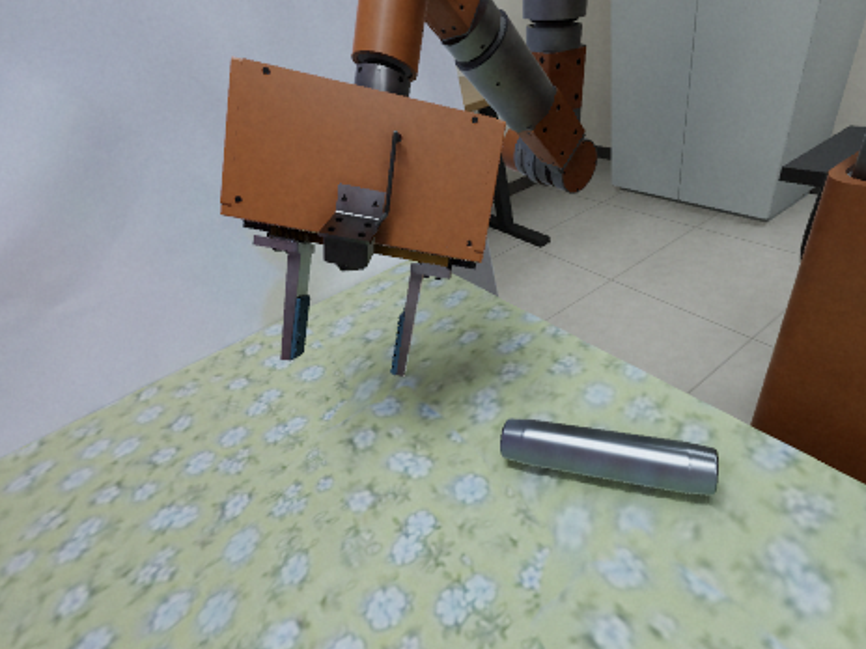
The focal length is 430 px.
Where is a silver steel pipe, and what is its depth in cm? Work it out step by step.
Position in the image: (641, 465)
Endpoints: (502, 434), (718, 473)
Apparent size = √((718 - 502)² + (473 - 434)²) = 219 px
Actual size ≈ 13.8 cm
Depth = focal length × actual size / apparent size = 430 × 13.8 / 219 = 27.1 cm
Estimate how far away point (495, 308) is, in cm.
48.4
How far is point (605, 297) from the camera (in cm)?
174.1
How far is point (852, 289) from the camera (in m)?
0.25
